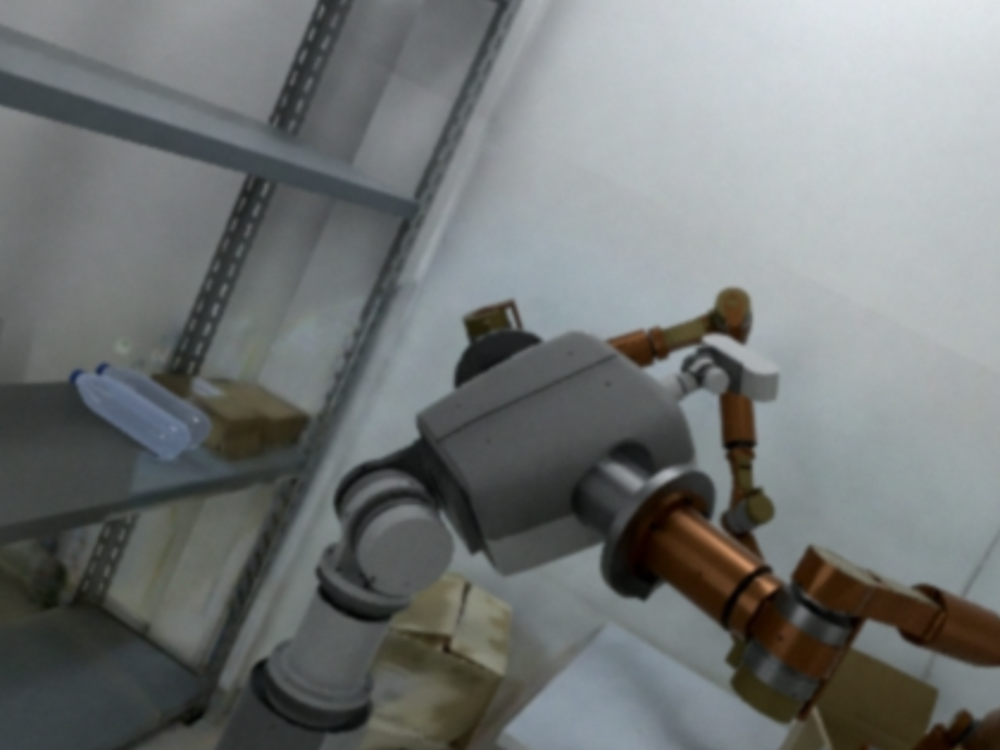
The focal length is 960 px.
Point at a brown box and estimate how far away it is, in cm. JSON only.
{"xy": [246, 417], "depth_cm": 198.0}
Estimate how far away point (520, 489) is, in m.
1.089
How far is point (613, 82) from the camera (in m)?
1.979
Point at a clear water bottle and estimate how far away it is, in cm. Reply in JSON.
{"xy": [108, 389], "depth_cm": 181.4}
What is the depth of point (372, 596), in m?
1.134
